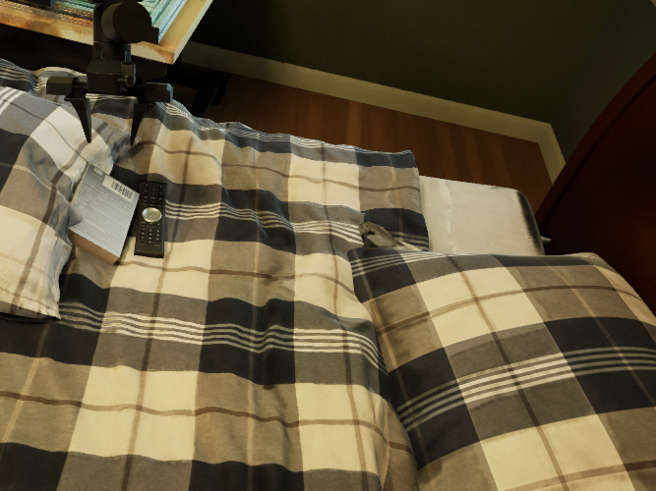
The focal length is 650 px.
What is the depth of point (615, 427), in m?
0.810
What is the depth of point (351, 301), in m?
1.086
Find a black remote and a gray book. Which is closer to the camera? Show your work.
Black remote: pixel (150, 196), depth ≈ 118.9 cm
Gray book: pixel (95, 232), depth ≈ 105.4 cm
Comparison: 105.4 < 118.9
Answer: gray book
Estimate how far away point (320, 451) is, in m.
0.809
